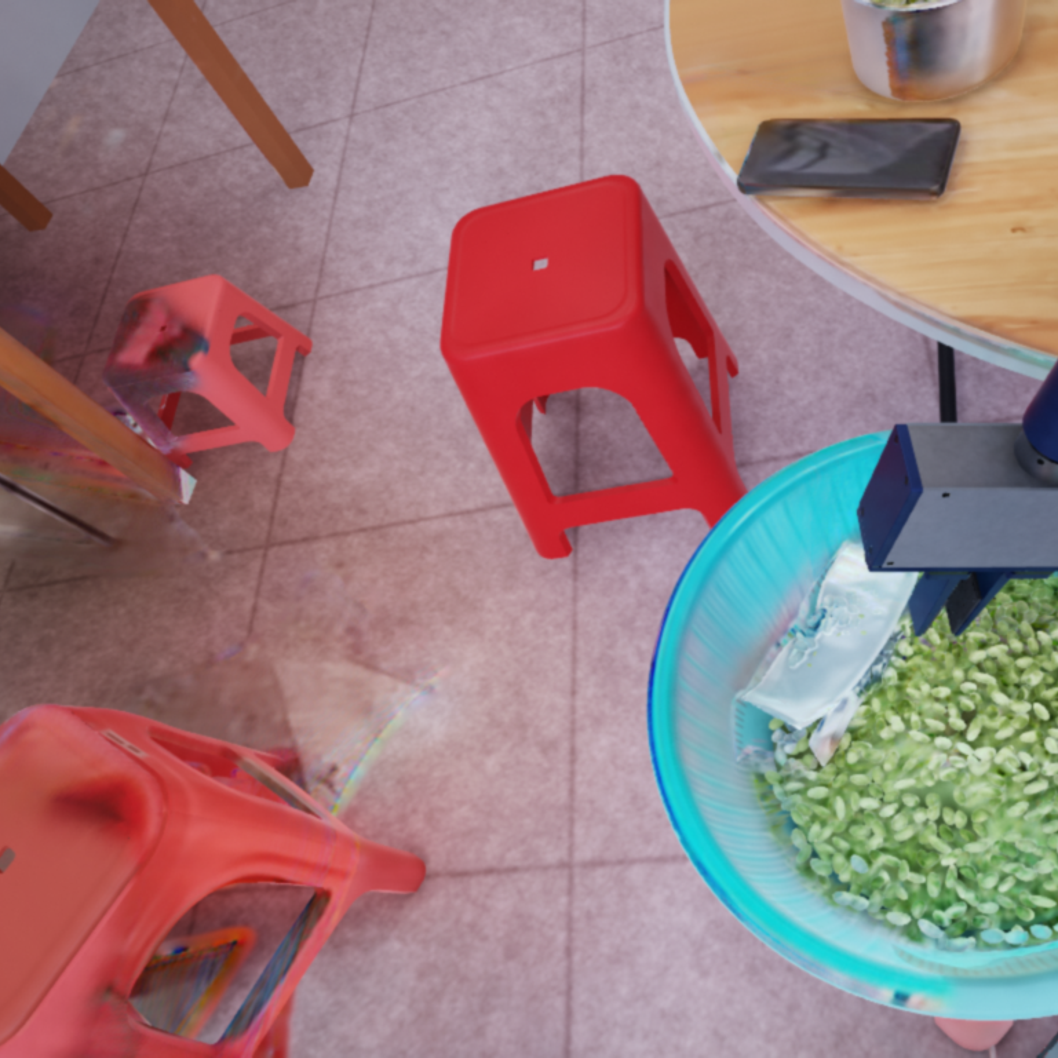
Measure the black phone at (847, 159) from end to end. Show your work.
Actual span ≈ 16.1 cm
Edges: (743, 159), (954, 159)
Span in the image = 954 - 743 = 211 px
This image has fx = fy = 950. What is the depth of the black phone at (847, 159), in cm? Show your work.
Depth = focal length · actual span / span in the image = 950 · 16.1 / 211 = 72.5 cm
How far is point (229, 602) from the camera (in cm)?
168.7
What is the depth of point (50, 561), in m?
1.867
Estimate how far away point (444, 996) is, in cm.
125.9
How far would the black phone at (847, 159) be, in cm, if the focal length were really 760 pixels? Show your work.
Depth = focal length · actual span / span in the image = 760 · 16.1 / 211 = 58.0 cm
